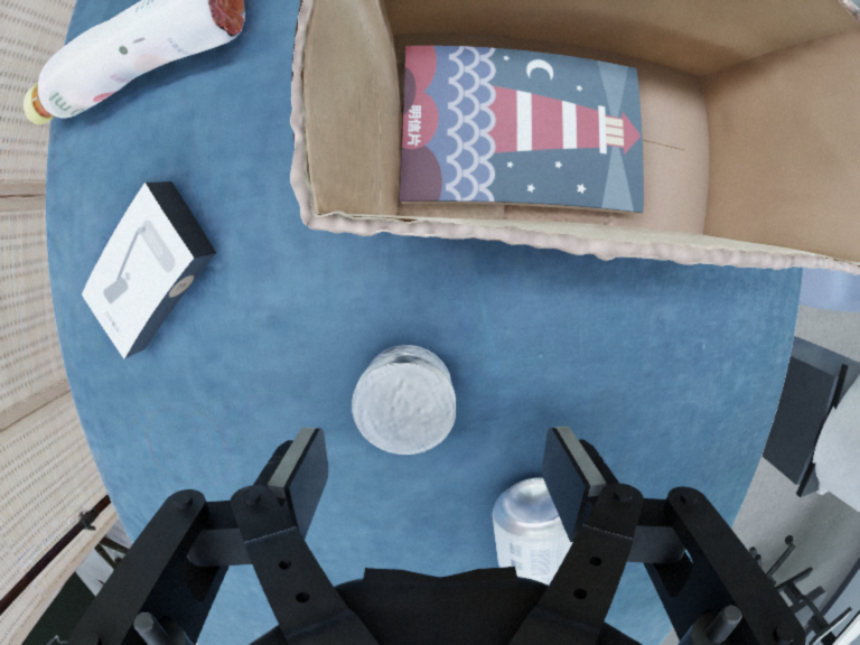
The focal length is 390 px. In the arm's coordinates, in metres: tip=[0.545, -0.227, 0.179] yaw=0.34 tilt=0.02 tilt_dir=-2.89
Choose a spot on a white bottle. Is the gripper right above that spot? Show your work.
White bottle: pixel (113, 49)
Where the gripper would land: (436, 349)
Gap right in the picture ≈ -0.215 m
Gap up in the picture ≈ 0.216 m
Picture right, in the arm's axes = (cos(yaw), sin(yaw)) = (cos(0.34), sin(0.34)) = (0.943, 0.333)
Picture up, in the arm's axes = (-sin(yaw), cos(yaw)) = (-0.333, 0.943)
Move = gap right · picture right + gap up · picture up = -0.215 · (0.943, 0.333) + 0.216 · (-0.333, 0.943) = (-0.275, 0.132) m
Target = tip + move = (0.545, -0.227) + (-0.275, 0.132) = (0.270, -0.095) m
Distance to move = √((-0.275)² + 0.132²) = 0.305 m
Lined up (within 0.02 m)? 0.305 ≥ 0.02, so no
